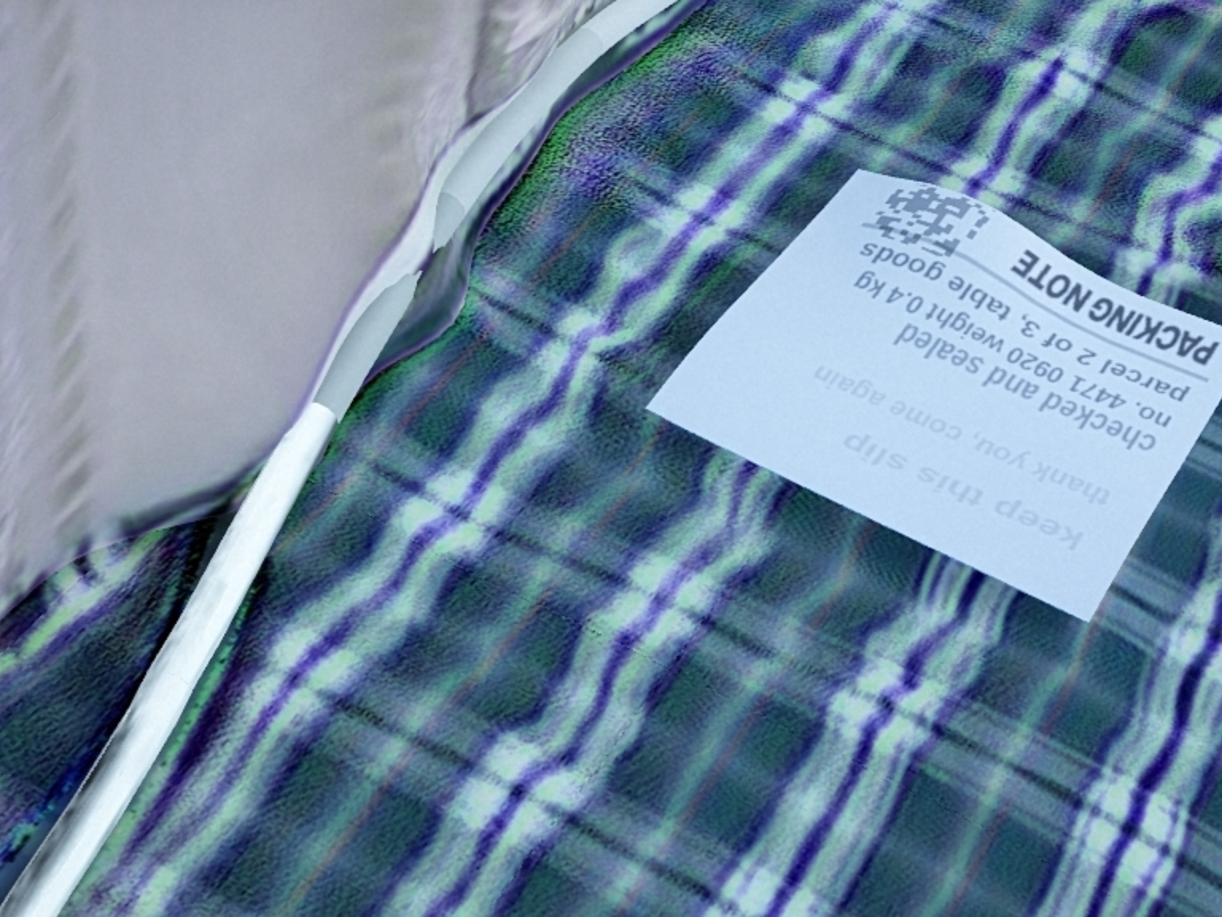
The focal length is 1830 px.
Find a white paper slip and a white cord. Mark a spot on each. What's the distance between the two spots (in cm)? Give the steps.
White paper slip: at (931, 303), depth ≈ 32.0 cm
White cord: at (279, 476), depth ≈ 27.5 cm
Difference in the image plane ≈ 10.7 cm
Depth difference = 32.0 − 27.5 = 4.5 cm
Distance = √(difference in the image plane² + depth difference²) = √(10.7² + 4.5²) = 11.6 cm
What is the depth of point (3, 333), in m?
0.225
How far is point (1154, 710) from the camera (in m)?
0.274
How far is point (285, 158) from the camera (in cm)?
27.4
